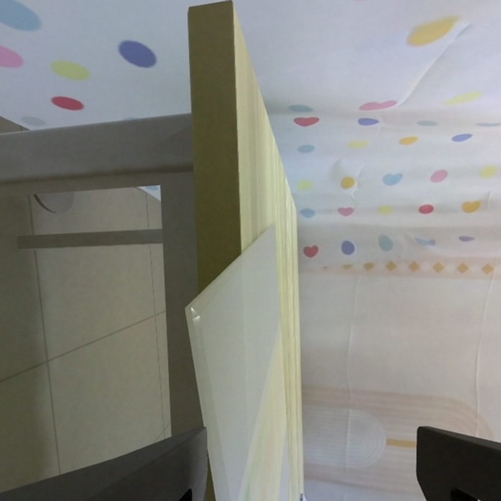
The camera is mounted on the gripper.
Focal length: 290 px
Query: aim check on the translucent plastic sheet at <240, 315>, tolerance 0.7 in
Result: No
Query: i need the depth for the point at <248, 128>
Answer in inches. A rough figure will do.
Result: 7 in
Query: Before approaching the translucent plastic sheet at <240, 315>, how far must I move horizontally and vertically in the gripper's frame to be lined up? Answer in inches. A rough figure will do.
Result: 1 in left, then 1 in up
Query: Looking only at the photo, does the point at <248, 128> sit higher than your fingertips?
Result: Yes
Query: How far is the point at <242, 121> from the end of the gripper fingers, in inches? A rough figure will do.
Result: 6 in
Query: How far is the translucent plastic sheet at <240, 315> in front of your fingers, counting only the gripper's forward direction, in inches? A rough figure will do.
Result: 2 in
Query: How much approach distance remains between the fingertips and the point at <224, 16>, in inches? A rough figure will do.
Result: 3 in
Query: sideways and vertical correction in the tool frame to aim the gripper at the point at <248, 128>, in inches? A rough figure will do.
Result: 1 in left, then 5 in up
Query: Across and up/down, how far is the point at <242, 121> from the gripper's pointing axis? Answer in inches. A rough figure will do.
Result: 1 in left, then 5 in up
